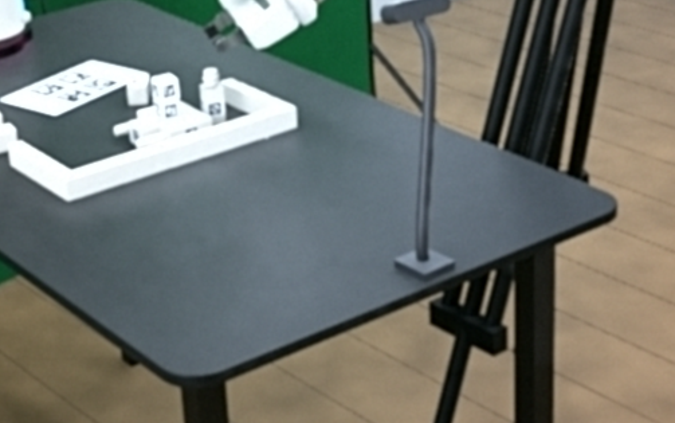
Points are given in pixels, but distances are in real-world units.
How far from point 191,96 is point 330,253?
2.042 ft

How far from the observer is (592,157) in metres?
4.113

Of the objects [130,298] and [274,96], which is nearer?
[130,298]

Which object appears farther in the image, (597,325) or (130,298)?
(597,325)

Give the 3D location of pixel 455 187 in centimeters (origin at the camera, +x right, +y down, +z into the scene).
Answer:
(15.9, -3.3, 218.8)

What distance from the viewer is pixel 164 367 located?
178.1cm

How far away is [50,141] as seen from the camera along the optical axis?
2403 millimetres

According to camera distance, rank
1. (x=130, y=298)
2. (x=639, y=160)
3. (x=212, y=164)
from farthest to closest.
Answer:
(x=639, y=160) > (x=212, y=164) > (x=130, y=298)

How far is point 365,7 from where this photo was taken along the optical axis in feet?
12.991

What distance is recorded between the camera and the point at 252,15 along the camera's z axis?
234.0 centimetres

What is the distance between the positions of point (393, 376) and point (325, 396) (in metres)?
0.150

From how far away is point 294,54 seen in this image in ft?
12.832

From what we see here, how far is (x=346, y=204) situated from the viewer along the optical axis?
2.152 metres

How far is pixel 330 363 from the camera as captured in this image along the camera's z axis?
3232 millimetres

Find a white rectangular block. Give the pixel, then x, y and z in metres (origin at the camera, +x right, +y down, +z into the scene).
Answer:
(208,89), at (-0.193, -0.183, 2.414)

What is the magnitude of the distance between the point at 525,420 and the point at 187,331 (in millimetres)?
603

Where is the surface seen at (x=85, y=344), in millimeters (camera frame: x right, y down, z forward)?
(-524, 276, 3341)

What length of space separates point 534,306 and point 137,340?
23.04 inches
